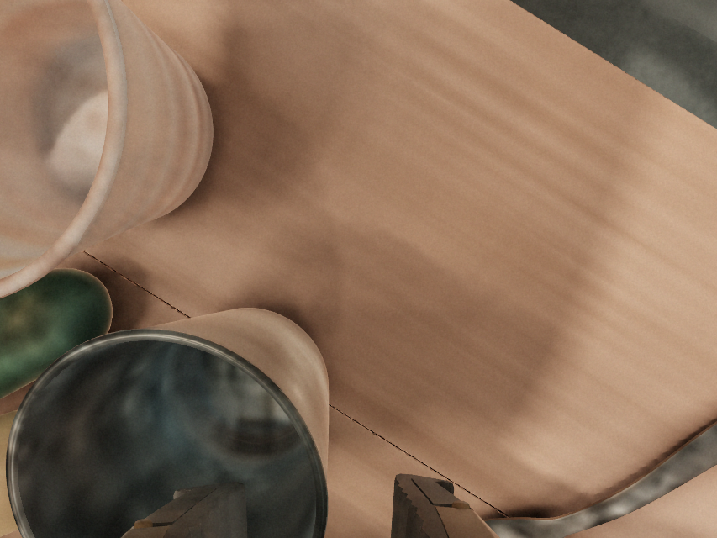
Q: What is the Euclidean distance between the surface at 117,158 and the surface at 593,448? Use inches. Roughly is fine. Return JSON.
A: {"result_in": 7}
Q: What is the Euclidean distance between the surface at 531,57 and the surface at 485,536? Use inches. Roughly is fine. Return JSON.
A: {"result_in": 6}
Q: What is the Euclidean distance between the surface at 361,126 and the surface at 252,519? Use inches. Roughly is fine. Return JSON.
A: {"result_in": 5}
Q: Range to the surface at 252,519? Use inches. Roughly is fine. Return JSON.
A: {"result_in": 7}
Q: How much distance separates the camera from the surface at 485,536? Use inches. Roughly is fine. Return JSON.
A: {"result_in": 4}
